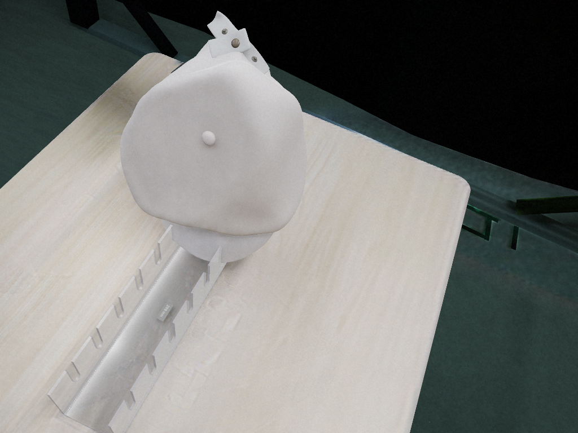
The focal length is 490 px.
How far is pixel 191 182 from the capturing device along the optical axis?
0.52 metres

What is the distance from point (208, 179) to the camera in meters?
0.51

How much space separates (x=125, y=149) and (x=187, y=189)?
0.08 meters

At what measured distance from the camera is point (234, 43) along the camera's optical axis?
509mm

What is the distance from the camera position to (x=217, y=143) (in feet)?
1.58

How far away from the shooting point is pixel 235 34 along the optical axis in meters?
0.51

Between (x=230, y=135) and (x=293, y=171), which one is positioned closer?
(x=230, y=135)

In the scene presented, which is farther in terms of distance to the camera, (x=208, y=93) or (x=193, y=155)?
(x=193, y=155)

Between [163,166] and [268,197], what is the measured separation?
0.379 ft

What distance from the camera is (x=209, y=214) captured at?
53.0 centimetres

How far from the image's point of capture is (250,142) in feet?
1.54

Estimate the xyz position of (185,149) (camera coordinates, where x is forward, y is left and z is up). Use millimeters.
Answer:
(499, 104, 68)

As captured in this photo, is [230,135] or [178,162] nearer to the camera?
[230,135]

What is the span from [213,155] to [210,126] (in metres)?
0.03

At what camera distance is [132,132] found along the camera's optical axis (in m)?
0.51

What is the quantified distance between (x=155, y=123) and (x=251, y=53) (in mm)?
125

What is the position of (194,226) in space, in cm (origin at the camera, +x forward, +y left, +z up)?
(54.9, 10.5, -1.1)
